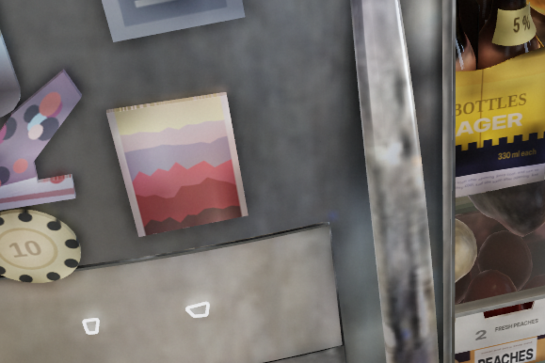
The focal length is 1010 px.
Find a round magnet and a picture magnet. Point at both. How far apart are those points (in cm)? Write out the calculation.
Round magnet: at (29, 237), depth: about 59.1 cm
Picture magnet: at (199, 174), depth: about 57.5 cm
Gap in the image plane: about 10.8 cm
Depth gap = 59.1 - 57.5 = 1.6 cm
Straight-line distance = sqrt(gap in the image plane^2 + depth gap^2) = sqrt(10.8^2 + 1.6^2) = 10.9 cm
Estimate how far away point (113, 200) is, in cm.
58.3
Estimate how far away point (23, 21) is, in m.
0.50
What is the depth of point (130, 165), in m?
0.56
